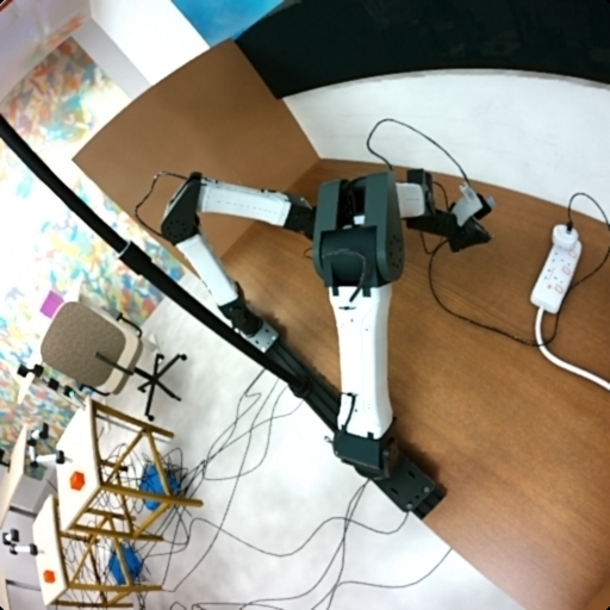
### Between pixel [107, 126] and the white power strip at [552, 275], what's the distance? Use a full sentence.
The white power strip at [552, 275] lies at a distance from pixel [107, 126] of about 136.8 cm.

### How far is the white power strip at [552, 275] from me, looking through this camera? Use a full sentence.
The estimated depth of the white power strip at [552, 275] from the camera is 45.9 cm.

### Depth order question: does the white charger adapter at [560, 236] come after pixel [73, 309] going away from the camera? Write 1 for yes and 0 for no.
0

